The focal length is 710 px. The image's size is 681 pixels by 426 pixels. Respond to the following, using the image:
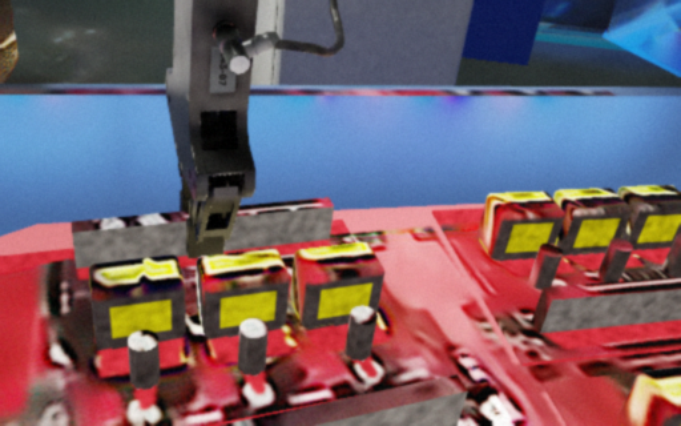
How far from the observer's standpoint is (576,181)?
1.507 ft

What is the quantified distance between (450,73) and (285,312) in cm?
33.5

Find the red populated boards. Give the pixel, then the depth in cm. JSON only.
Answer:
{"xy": [405, 248], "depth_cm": 39.5}

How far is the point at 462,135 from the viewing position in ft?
1.370

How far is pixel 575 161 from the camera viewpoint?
0.450 meters

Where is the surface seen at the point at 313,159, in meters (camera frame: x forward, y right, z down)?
(0.403, -0.015, -0.030)

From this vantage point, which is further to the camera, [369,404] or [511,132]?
[511,132]

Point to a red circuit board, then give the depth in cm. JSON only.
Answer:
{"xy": [580, 257], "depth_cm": 40.3}

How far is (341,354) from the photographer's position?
319mm

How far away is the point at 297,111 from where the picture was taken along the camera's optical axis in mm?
384

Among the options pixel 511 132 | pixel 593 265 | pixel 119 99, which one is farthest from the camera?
pixel 511 132

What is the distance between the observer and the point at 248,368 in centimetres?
30.1

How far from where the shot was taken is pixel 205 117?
306 mm

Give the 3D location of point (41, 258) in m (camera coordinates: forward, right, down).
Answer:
(0.350, -0.146, 0.022)

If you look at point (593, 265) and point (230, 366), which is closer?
point (230, 366)

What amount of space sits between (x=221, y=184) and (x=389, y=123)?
0.447ft

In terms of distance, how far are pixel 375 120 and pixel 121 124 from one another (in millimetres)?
136

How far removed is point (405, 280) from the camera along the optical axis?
372 mm

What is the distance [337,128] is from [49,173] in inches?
6.03
